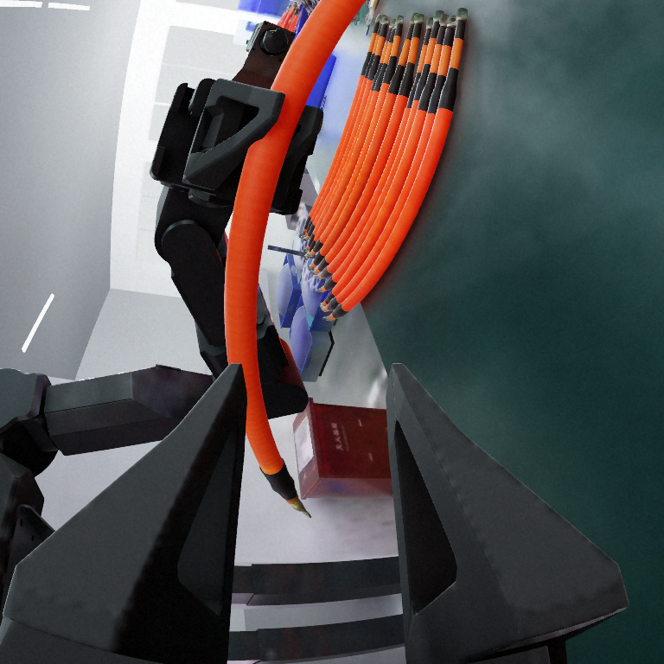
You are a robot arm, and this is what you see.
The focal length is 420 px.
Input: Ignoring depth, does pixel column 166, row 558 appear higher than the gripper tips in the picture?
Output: no
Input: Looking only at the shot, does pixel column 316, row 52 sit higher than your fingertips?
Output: yes
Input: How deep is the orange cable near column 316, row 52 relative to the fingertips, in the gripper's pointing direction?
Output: 0.130 m
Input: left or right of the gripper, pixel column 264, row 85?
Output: left
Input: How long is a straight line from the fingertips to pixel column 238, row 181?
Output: 0.169 m
